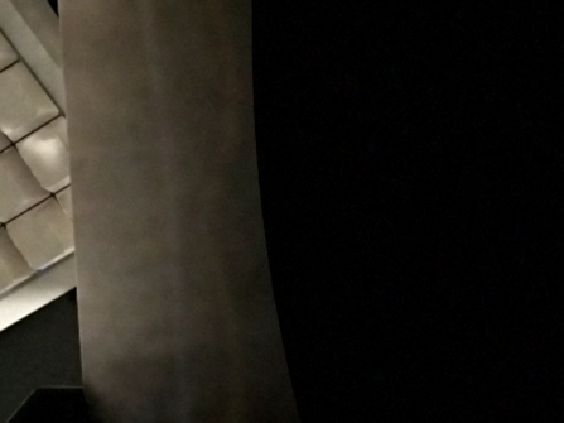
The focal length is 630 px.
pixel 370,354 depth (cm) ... 6.8
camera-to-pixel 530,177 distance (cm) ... 6.2
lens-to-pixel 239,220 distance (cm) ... 2.0
